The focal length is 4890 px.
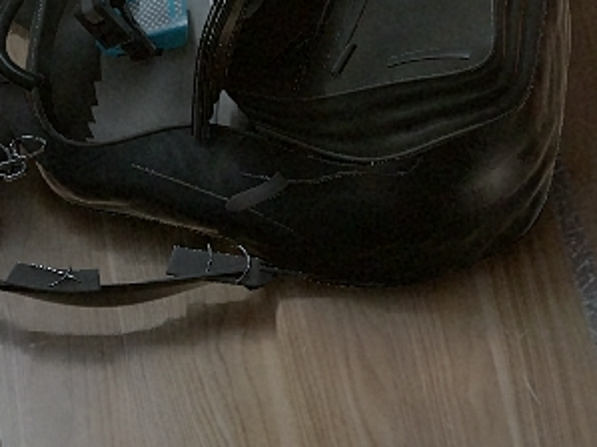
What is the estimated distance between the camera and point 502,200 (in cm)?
382.2

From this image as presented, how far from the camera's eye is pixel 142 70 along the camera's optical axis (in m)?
3.923

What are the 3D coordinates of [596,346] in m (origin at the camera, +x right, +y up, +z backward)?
(0.232, -0.096, -3.805)

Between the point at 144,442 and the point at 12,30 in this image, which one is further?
the point at 12,30

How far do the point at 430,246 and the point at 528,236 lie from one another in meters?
0.104

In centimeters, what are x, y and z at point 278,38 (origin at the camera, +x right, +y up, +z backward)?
(-1.6, 14.6, -385.8)

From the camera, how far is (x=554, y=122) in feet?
12.625

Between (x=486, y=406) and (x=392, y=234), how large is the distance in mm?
155

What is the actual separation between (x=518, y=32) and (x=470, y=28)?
4.1 cm

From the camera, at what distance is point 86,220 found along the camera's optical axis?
154.05 inches

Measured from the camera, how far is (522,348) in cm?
380.6

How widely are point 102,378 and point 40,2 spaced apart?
36.2 cm

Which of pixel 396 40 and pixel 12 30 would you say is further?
pixel 12 30

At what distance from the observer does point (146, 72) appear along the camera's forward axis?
392.1 centimetres

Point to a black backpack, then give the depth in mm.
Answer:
[340, 166], 3790 mm

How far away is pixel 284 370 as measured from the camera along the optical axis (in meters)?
3.799

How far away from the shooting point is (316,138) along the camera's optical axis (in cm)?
380.0
